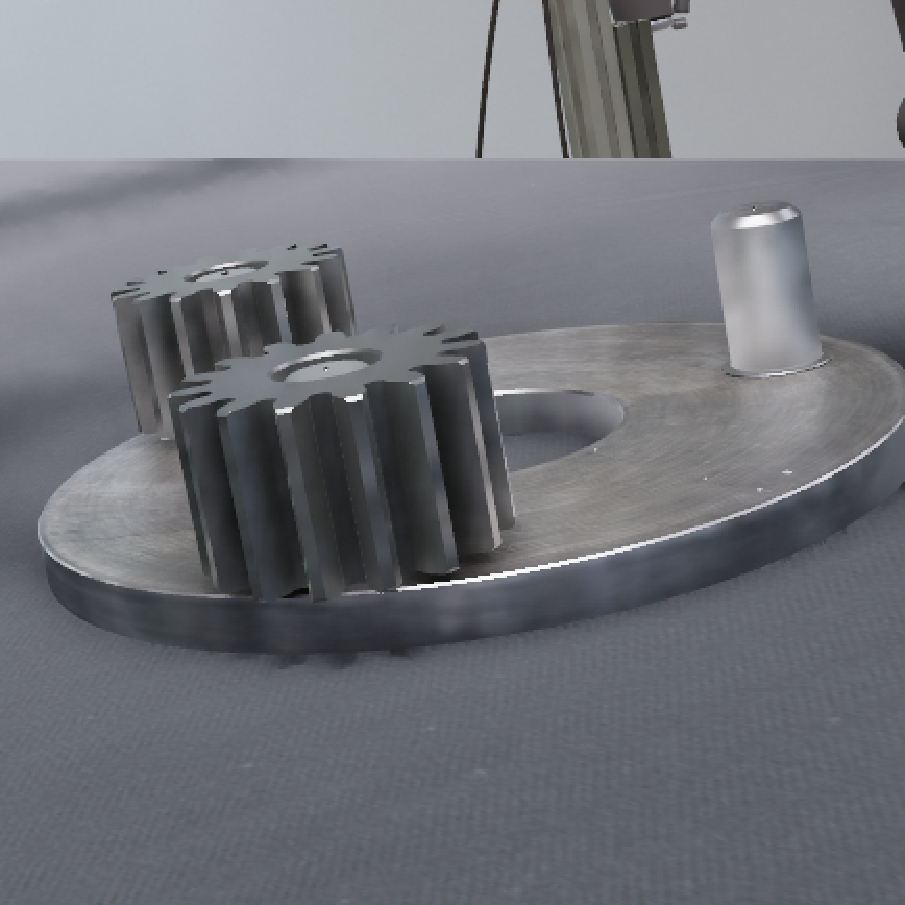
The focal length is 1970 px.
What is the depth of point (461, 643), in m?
0.249
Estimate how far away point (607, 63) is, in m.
1.403
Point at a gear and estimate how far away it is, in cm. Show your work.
Location: (390, 441)
Opposite edges: (187, 495), (500, 433)
Size in the image = √((500 - 187)² + (495 - 433)²) = 319 px
Actual size ≈ 4.1 cm
Depth = focal length · actual size / size in the image = 1970 · 4.1 / 319 = 25.3 cm
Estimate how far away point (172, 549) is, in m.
0.284
